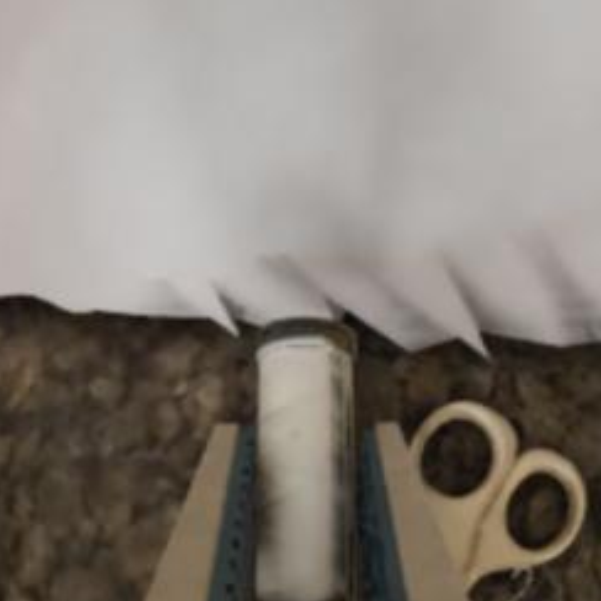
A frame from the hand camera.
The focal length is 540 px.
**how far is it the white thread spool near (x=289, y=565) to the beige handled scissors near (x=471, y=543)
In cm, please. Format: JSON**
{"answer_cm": 7.0}

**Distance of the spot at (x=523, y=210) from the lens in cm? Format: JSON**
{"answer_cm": 11.5}

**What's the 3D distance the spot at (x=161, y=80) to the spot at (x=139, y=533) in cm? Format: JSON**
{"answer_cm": 12.3}

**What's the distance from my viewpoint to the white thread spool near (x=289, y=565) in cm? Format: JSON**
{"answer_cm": 8.4}

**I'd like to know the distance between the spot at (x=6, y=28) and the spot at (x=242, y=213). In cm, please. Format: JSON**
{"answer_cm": 14.8}

